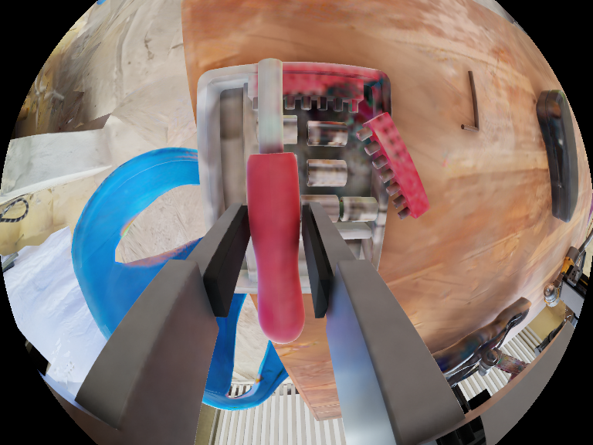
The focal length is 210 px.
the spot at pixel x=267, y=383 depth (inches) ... 11.8
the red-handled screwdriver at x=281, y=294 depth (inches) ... 2.8
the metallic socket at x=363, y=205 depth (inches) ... 4.7
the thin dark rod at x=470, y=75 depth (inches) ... 4.1
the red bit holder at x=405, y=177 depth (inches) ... 4.0
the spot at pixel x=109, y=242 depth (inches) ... 5.9
